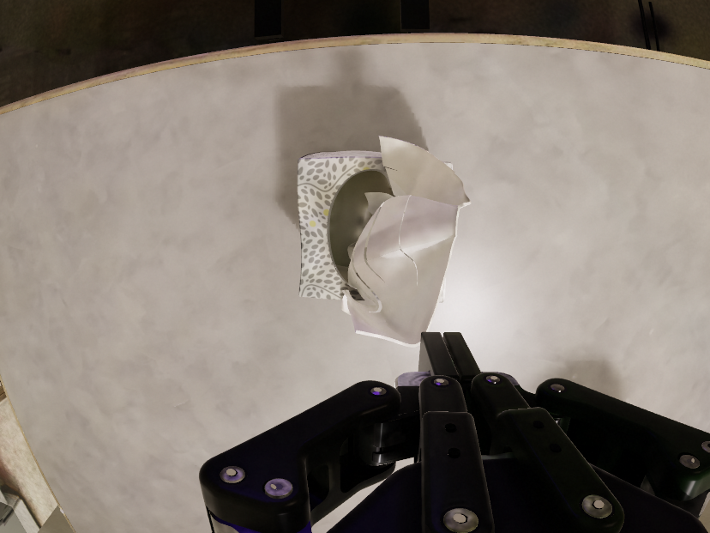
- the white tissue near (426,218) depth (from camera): 23.3 cm.
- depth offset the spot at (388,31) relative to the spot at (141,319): 57.4 cm.
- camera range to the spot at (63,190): 45.7 cm.
